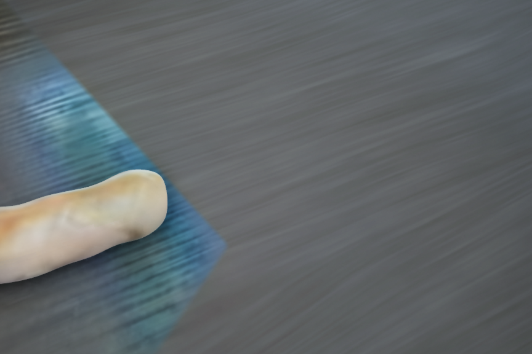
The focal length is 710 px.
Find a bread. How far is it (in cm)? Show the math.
Pixel: (39, 239)
Edge pixels: (56, 193), (75, 261)
Apparent size = sqrt((75 - 56)**2 + (261 - 193)**2) = 71 px
Physical size ~ 3.1 cm
Depth = focal length * physical size / apparent size = 710 * 3.1 / 71 = 31.0 cm
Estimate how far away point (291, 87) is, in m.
0.399
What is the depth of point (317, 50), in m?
0.419
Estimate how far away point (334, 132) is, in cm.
38.2
